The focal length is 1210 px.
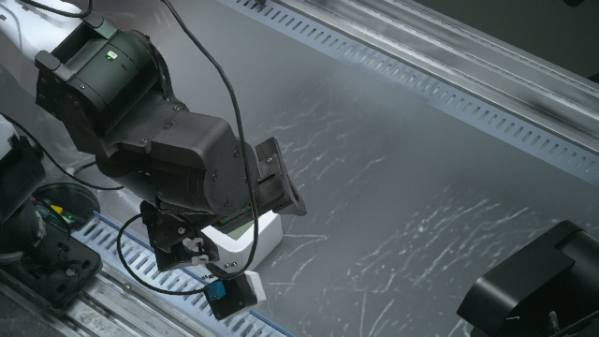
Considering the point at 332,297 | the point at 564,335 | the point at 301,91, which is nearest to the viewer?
the point at 564,335

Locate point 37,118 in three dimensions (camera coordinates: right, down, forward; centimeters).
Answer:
(-30.3, -5.8, 139.6)

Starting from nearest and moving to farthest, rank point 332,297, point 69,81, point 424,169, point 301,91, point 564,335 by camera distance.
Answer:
1. point 564,335
2. point 69,81
3. point 332,297
4. point 424,169
5. point 301,91

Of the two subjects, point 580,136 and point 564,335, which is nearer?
point 564,335

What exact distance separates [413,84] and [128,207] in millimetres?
354

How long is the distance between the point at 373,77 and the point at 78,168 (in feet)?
1.159

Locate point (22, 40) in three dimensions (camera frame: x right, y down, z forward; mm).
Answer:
(-205, -95, 894)

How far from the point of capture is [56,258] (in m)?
1.233

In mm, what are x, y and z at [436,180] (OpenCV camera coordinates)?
(147, 13, 1293)

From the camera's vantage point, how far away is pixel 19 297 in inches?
48.86

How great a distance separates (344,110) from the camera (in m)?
1.367

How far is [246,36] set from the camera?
4.779 feet

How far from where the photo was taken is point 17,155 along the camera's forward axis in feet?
3.736

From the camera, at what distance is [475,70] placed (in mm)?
1391

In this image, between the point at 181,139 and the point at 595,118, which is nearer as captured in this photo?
the point at 181,139

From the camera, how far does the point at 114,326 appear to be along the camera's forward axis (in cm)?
121.0

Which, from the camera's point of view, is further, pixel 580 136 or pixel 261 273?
pixel 580 136

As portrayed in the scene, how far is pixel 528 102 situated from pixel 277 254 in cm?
34.0

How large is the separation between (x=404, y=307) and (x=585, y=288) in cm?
49.8

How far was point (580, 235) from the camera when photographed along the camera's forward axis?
731 mm

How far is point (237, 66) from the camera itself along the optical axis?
4.676 feet

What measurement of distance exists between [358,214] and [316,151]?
101 millimetres

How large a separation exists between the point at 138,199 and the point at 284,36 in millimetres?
288
